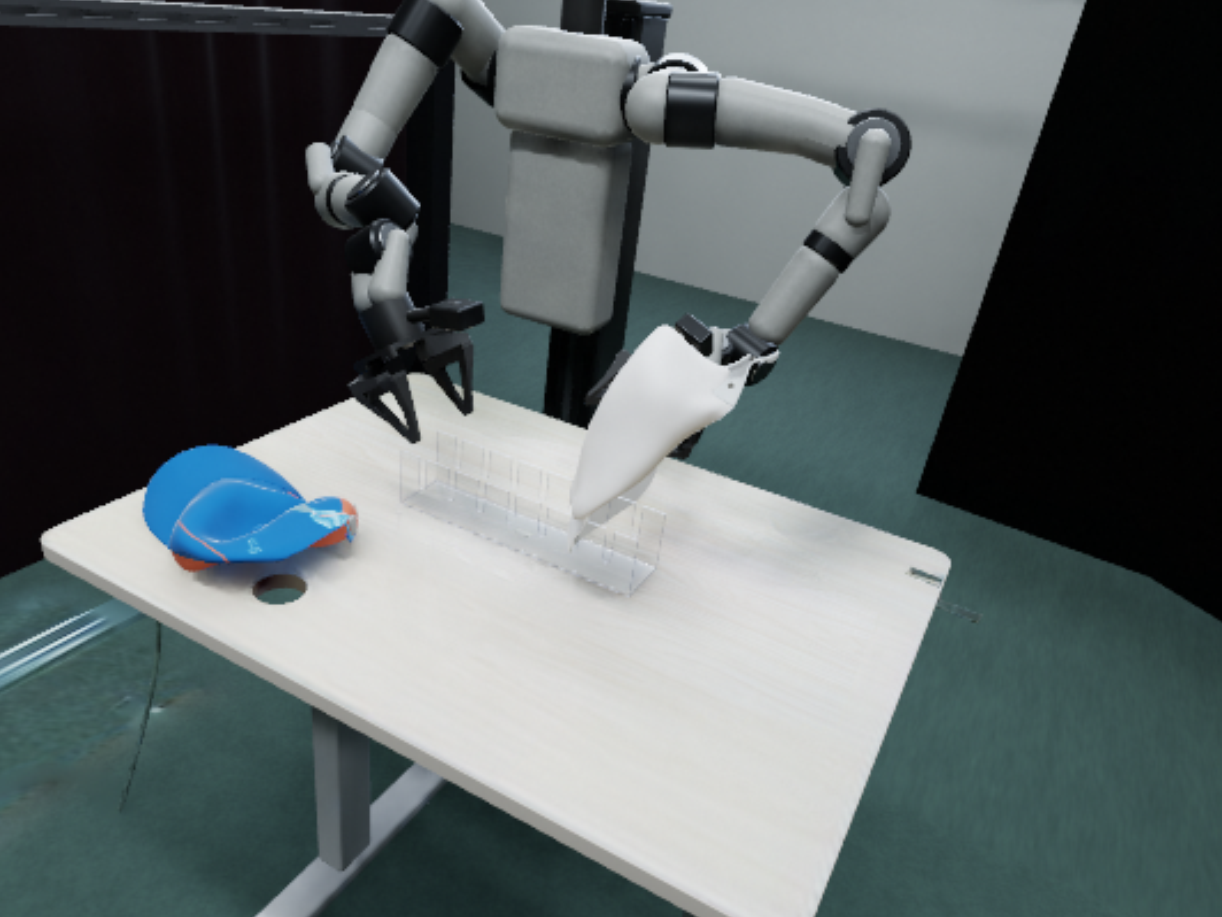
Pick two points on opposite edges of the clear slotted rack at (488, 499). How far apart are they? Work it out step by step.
Actual span: about 30.4 cm
Opposite edges: (400, 456), (658, 559)
Span in the image = sqrt((658 - 400)^2 + (559 - 456)^2) = 278 px
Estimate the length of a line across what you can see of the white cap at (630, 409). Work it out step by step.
Actual span: about 8.0 cm
Opposite edges: (608, 387), (671, 450)
Span in the image = sqrt((671 - 608)^2 + (450 - 387)^2) = 89 px
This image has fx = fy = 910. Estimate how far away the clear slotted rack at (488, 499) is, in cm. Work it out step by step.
Depth = focal length * actual span / span in the image = 910 * 30.4 / 278 = 99.5 cm
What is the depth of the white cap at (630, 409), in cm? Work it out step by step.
Depth = focal length * actual span / span in the image = 910 * 8.0 / 89 = 81.8 cm
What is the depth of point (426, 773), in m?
1.565
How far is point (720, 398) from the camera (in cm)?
80.4
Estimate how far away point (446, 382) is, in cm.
103.1
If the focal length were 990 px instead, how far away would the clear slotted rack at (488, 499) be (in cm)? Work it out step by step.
Depth = focal length * actual span / span in the image = 990 * 30.4 / 278 = 108.3 cm
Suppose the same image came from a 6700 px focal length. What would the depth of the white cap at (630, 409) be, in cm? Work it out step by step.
Depth = focal length * actual span / span in the image = 6700 * 8.0 / 89 = 602.2 cm
